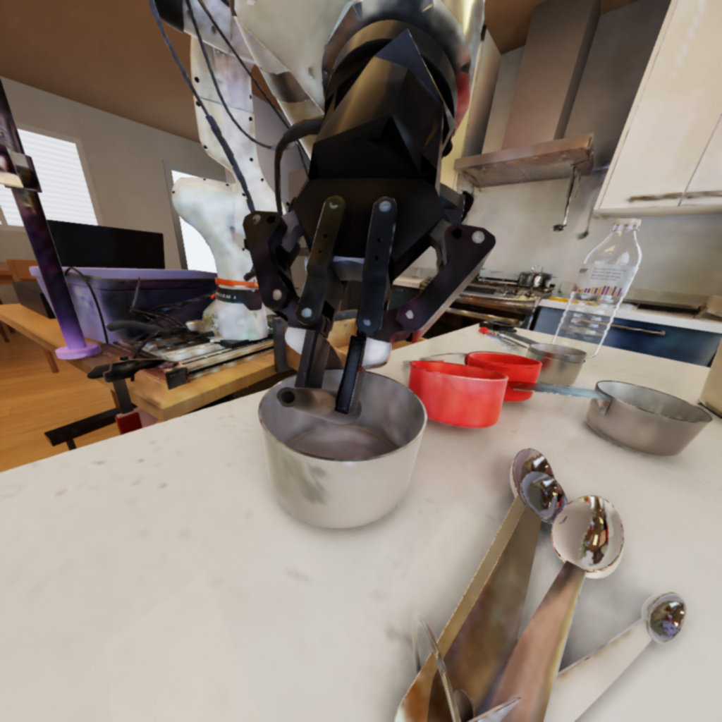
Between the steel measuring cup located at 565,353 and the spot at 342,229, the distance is thirteen inches.
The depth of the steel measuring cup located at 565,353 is twelve inches.
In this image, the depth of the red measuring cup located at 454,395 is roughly seven inches.
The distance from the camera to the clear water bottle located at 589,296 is fourteen inches.
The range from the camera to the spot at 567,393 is eight inches.
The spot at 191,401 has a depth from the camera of twenty inches.
